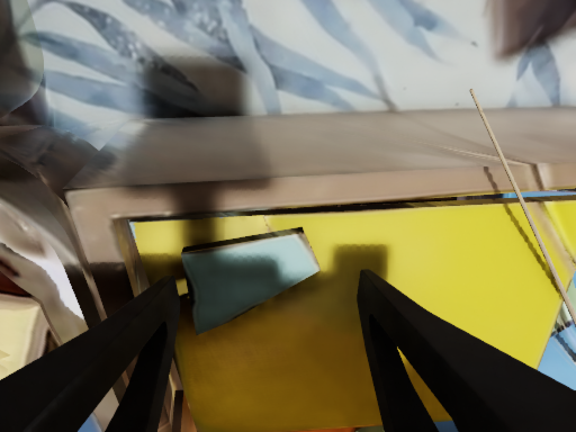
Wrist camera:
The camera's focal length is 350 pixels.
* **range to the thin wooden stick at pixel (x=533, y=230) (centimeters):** 11.4
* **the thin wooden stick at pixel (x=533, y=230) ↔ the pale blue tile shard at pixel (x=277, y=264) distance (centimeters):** 8.6
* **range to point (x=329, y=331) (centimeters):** 13.9
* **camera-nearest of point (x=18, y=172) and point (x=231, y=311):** point (x=18, y=172)
